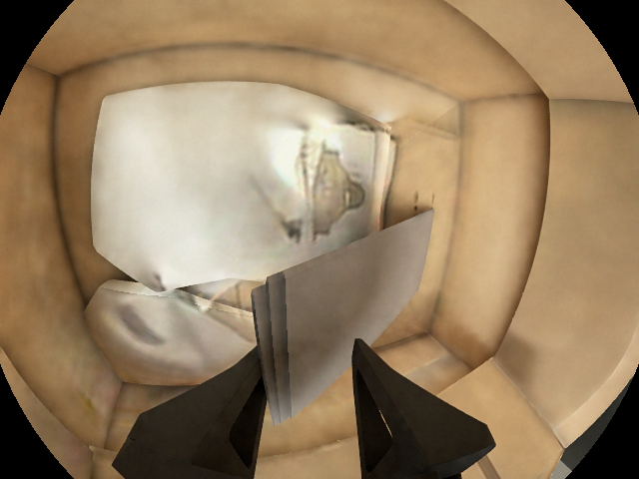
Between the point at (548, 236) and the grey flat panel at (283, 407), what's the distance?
approx. 21.3 cm
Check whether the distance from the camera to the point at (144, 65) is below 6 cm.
no
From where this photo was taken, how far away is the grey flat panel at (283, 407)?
approx. 9.5 cm
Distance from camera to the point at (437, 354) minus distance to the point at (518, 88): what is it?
approx. 12.6 cm
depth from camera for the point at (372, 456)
approx. 6.3 cm
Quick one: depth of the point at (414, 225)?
approx. 16.9 cm
